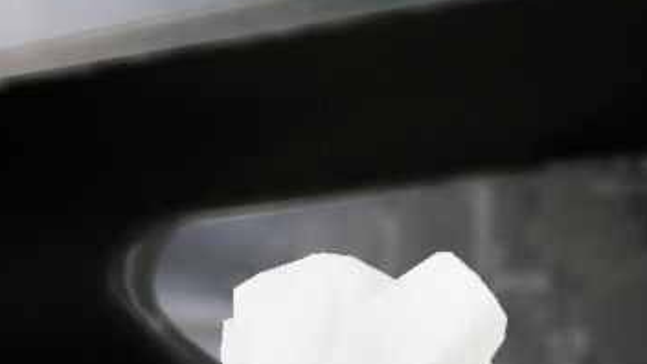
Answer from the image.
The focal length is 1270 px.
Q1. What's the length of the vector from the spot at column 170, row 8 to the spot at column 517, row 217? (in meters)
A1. 0.120 m.

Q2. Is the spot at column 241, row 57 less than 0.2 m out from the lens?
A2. Yes.

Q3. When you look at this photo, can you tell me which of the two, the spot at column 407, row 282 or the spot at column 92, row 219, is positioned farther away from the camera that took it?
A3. The spot at column 92, row 219.

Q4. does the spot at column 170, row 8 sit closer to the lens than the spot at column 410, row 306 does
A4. No.

